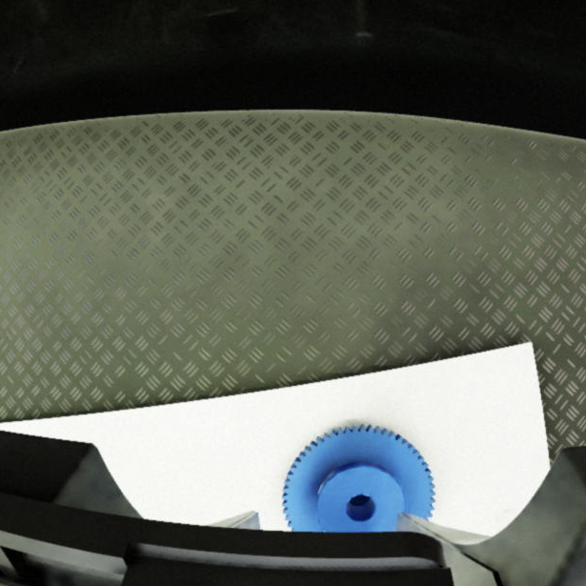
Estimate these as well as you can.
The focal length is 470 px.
Which one is farther, camera-wise: point [168, 374] or point [13, 35]?
point [13, 35]
Between point [477, 161] and point [487, 100], what's closest to the camera?
point [477, 161]
What's the depth to point [111, 300] in millimetres?
216 millimetres
Give me the direct distance from point [63, 418] to point [487, 100]. In millimetres, please.
971 millimetres
Range to point [63, 418] in millimetres?
200 millimetres
What is the distance between the camera and point [471, 99] in millimetres?
879 millimetres
